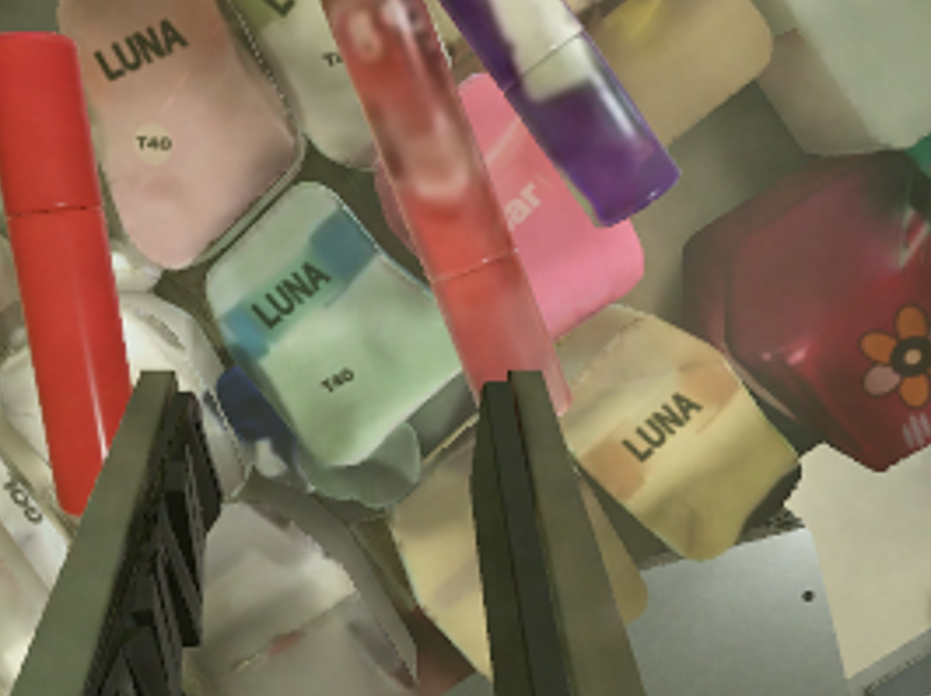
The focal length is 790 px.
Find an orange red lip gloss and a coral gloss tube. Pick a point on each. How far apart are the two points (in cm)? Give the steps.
Orange red lip gloss: at (57, 309), depth ~ 13.9 cm
Coral gloss tube: at (386, 40), depth ~ 13.1 cm
Offset in the image plane ~ 7.3 cm
Depth offset = 13.9 - 13.1 = 0.8 cm
Distance = sqrt(offset in the image plane**2 + depth offset**2) = sqrt(7.3**2 + 0.8**2) = 7.3 cm
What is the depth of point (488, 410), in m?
0.086
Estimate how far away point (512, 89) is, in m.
0.135
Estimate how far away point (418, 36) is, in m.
0.132
